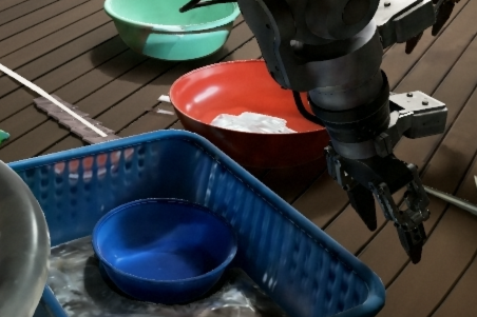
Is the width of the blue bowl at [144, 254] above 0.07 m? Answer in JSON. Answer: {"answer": true}
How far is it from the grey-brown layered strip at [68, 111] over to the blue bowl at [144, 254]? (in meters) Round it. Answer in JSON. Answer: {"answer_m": 0.4}
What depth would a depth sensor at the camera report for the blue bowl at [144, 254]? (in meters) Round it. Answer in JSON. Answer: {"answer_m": 1.0}
